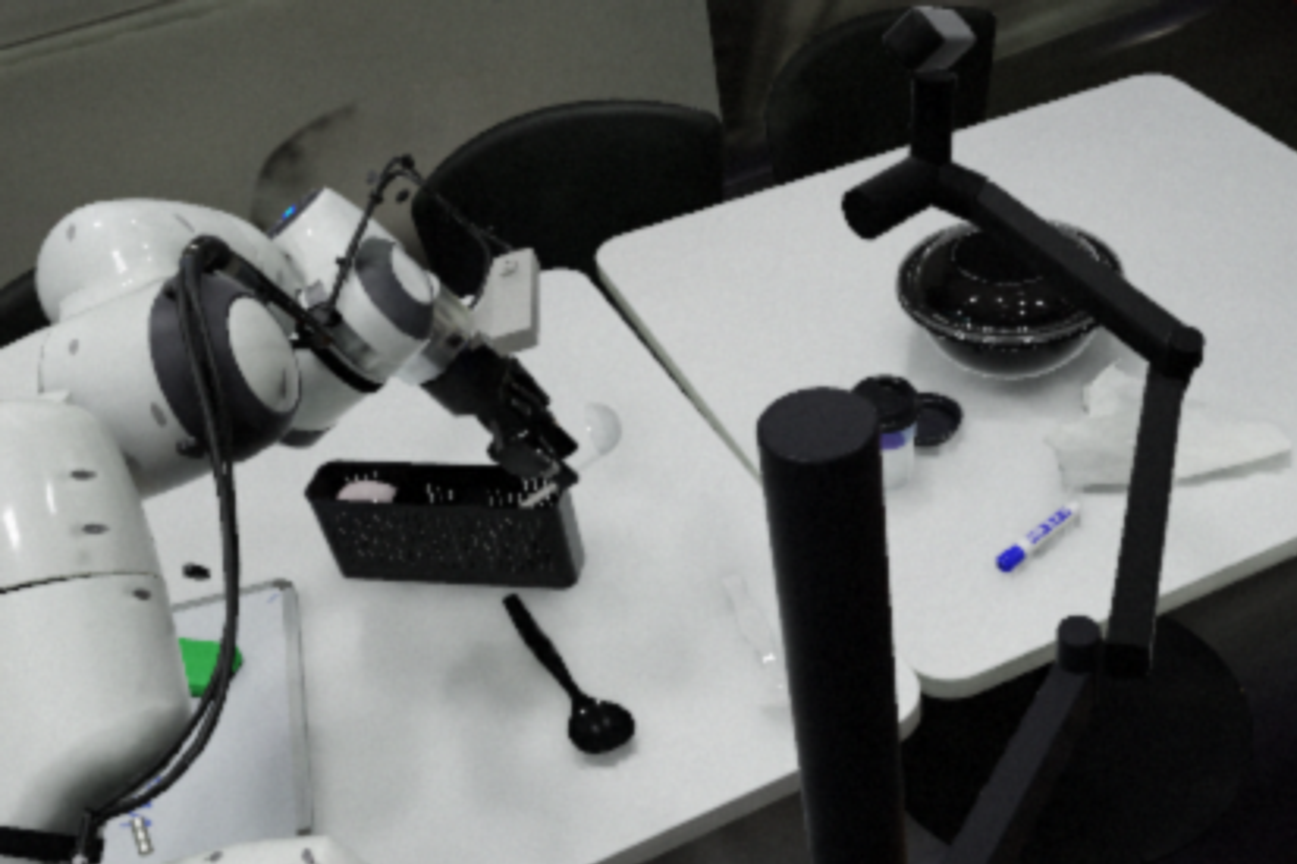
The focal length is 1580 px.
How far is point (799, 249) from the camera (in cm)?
203.8
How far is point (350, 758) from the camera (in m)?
1.436
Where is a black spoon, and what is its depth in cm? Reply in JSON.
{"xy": [613, 724], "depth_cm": 143.5}
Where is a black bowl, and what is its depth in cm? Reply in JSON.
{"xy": [1034, 353], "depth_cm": 172.2}
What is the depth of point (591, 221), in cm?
234.9
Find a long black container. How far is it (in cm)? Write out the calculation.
Location: (453, 554)
Opposite edges: (314, 517), (580, 530)
Size in the image = √((580 − 314)² + (530 − 517)²) = 266 px
Physical size ≈ 26.3 cm
Distance = focal length × physical size / size in the image = 1580 × 26.3 / 266 = 156.2 cm
